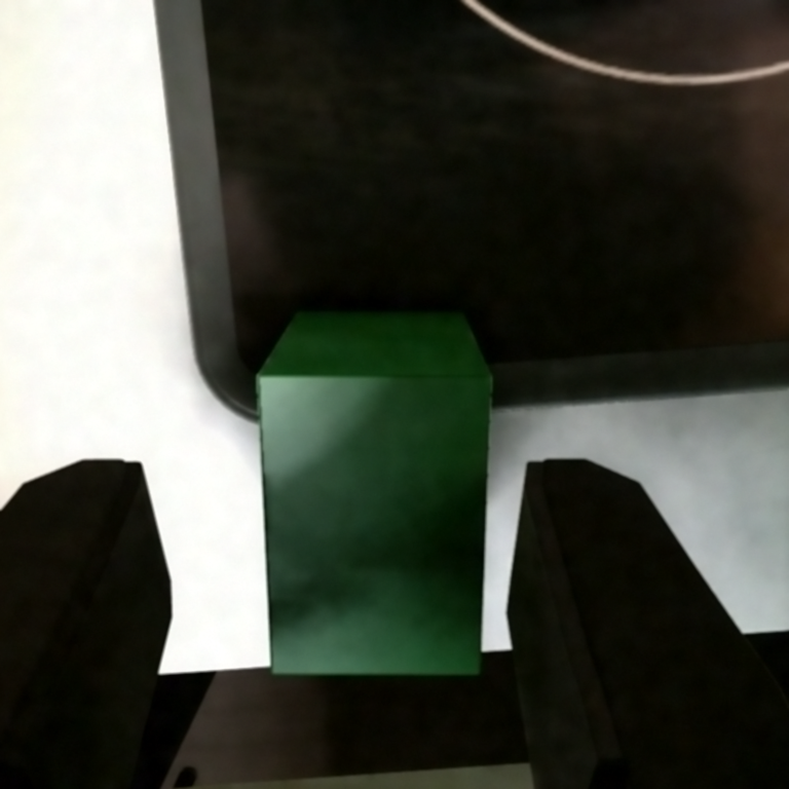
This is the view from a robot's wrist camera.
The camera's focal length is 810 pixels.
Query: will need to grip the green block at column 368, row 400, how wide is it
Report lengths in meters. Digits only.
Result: 0.025
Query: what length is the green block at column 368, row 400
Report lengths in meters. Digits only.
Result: 0.049
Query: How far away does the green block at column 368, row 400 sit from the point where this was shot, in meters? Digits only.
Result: 0.088
